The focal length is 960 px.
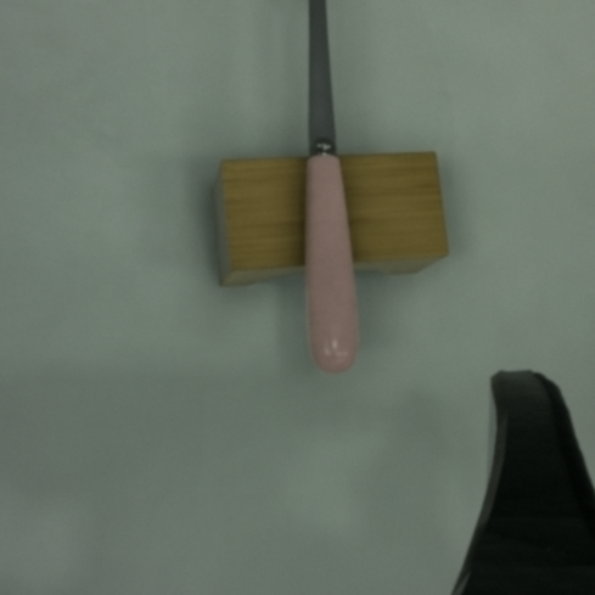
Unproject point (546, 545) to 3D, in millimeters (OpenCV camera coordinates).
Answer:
(19, 19, 75)

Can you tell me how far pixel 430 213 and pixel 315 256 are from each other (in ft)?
0.122

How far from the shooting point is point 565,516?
79mm

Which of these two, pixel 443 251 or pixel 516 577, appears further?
pixel 443 251

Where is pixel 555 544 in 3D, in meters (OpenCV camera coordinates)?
(0.020, 0.019, 0.075)

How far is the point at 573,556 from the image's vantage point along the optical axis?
73 millimetres

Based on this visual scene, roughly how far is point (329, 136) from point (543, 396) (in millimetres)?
155

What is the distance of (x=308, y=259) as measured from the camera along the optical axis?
23.8 cm

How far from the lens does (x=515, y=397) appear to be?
0.102 meters

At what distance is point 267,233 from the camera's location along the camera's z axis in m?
0.245

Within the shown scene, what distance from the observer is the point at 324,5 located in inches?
9.86

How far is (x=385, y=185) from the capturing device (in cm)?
25.2

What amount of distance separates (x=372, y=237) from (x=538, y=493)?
0.557 ft

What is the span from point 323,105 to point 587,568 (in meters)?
0.190

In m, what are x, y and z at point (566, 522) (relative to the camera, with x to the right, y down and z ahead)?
(0.022, 0.018, 0.078)

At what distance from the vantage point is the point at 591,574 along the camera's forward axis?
7.0 centimetres

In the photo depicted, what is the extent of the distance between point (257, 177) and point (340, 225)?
1.01 inches

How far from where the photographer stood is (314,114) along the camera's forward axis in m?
0.247

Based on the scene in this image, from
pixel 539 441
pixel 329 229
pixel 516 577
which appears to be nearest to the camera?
pixel 516 577

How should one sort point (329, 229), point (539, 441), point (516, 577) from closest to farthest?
point (516, 577) → point (539, 441) → point (329, 229)

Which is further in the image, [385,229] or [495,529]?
[385,229]
